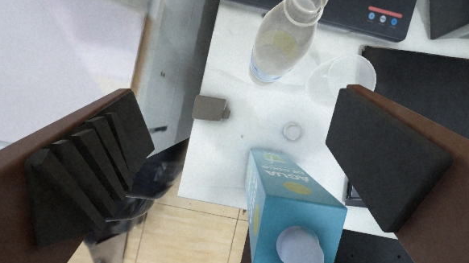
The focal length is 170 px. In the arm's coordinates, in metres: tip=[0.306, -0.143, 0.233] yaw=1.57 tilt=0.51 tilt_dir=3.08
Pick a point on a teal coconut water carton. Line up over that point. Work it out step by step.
Teal coconut water carton: at (268, 214)
Spot straight below the gripper: (238, 114)
Error right in the picture ≈ 0.025 m
Error up in the picture ≈ -0.086 m
Picture right, in the arm's axes = (cos(yaw), sin(yaw)) = (cos(1.57), sin(1.57)) = (0.001, 1.000)
Picture up, in the arm's axes = (-sin(yaw), cos(yaw)) = (-1.000, 0.001)
Move = error right * picture right + error up * picture up = 0.025 * (0.001, 1.000) + (-0.086) * (-1.000, 0.001) = (0.086, 0.025) m
New position = tip + move = (0.306, -0.143) + (0.086, 0.025) = (0.392, -0.118) m
Distance to move = sqrt(0.086^2 + 0.025^2) = 0.090 m
Lined up before the move (within 0.02 m)? 0.090 >= 0.02, so no
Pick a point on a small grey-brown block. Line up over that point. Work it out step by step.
Small grey-brown block: at (204, 108)
Spot straight below the gripper: (238, 114)
Error right in the picture ≈ -0.065 m
Error up in the picture ≈ 0.012 m
Picture right, in the arm's axes = (cos(yaw), sin(yaw)) = (cos(1.57), sin(1.57)) = (0.001, 1.000)
Picture up, in the arm's axes = (-sin(yaw), cos(yaw)) = (-1.000, 0.001)
Move = error right * picture right + error up * picture up = -0.065 * (0.001, 1.000) + 0.012 * (-1.000, 0.001) = (-0.012, -0.065) m
New position = tip + move = (0.306, -0.143) + (-0.012, -0.065) = (0.294, -0.208) m
Distance to move = sqrt((-0.012)^2 + (-0.065)^2) = 0.066 m
Lined up before the move (within 0.02 m)? 0.066 >= 0.02, so no
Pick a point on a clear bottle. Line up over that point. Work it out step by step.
Clear bottle: at (293, 14)
Spot straight below the gripper: (238, 114)
Error right in the picture ≈ 0.043 m
Error up in the picture ≈ 0.076 m
Picture right, in the arm's axes = (cos(yaw), sin(yaw)) = (cos(1.57), sin(1.57)) = (0.001, 1.000)
Picture up, in the arm's axes = (-sin(yaw), cos(yaw)) = (-1.000, 0.001)
Move = error right * picture right + error up * picture up = 0.043 * (0.001, 1.000) + 0.076 * (-1.000, 0.001) = (-0.076, 0.043) m
New position = tip + move = (0.306, -0.143) + (-0.076, 0.043) = (0.230, -0.100) m
Distance to move = sqrt((-0.076)^2 + 0.043^2) = 0.087 m
Lined up before the move (within 0.02 m)? 0.087 >= 0.02, so no
